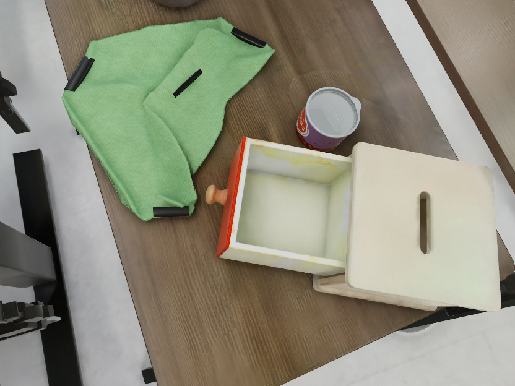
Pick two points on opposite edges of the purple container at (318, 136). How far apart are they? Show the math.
Physical size: about 5.8 cm
Edge pixels: (297, 120), (334, 147)
Apparent size = sqrt((334 - 297)^2 + (147 - 120)^2) = 46 px
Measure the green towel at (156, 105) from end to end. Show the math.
Physical size: about 19.5 cm
Edge pixels: (78, 65), (217, 137)
Apparent size = sqrt((217 - 78)^2 + (137 - 65)^2) = 157 px
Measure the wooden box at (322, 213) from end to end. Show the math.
Physical size: about 29.2 cm
Edge pixels: (205, 193), (496, 244)
Apparent size = sqrt((496 - 205)^2 + (244 - 193)^2) = 295 px
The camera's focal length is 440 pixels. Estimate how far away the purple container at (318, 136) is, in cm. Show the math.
Depth = focal length * physical size / apparent size = 440 * 5.8 / 46 = 55.5 cm
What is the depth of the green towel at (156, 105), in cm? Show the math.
Depth = focal length * physical size / apparent size = 440 * 19.5 / 157 = 54.6 cm
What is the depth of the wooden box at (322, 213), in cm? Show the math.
Depth = focal length * physical size / apparent size = 440 * 29.2 / 295 = 43.6 cm
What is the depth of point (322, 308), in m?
0.499
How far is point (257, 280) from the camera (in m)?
0.499
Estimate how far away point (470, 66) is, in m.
0.485
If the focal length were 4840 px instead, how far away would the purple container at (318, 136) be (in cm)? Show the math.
Depth = focal length * physical size / apparent size = 4840 * 5.8 / 46 = 610.3 cm
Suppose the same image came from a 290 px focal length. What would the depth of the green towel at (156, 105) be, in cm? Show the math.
Depth = focal length * physical size / apparent size = 290 * 19.5 / 157 = 36.0 cm
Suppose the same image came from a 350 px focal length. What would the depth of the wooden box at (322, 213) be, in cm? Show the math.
Depth = focal length * physical size / apparent size = 350 * 29.2 / 295 = 34.6 cm
